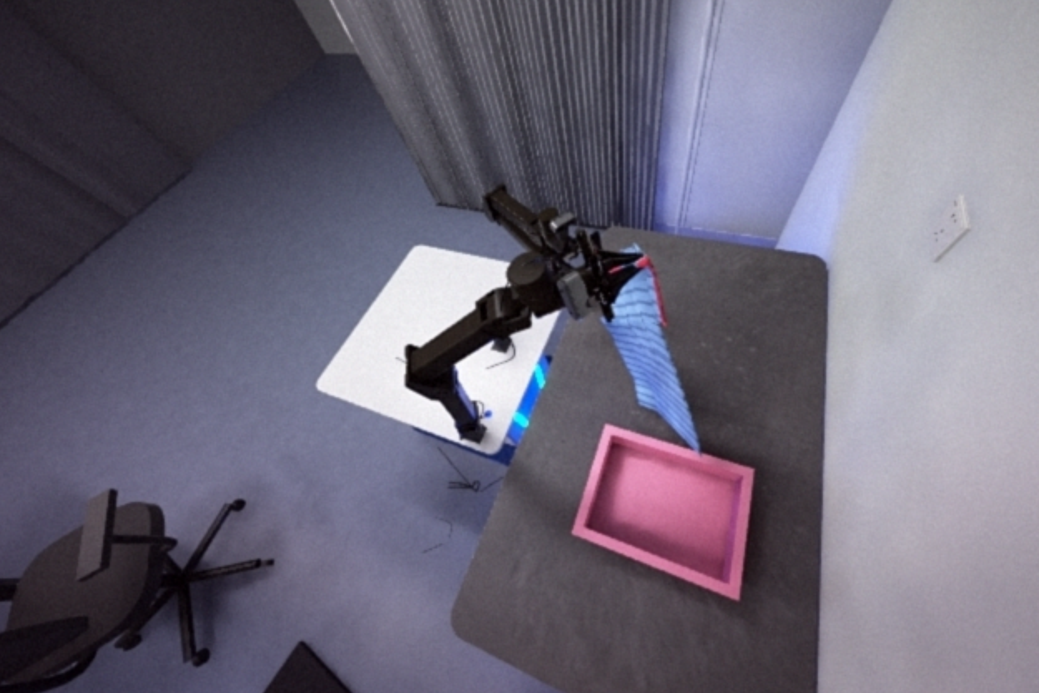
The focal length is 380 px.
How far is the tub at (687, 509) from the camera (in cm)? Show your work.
Actual size ~ 27.3 cm
Edge pixels: (655, 566), (691, 450)
Size in the image = sqrt((691 - 655)**2 + (566 - 450)**2) = 121 px
Depth = focal length * actual size / size in the image = 380 * 27.3 / 121 = 85.7 cm
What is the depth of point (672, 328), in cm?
122.2
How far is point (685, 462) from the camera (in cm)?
98.2
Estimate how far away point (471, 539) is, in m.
1.669
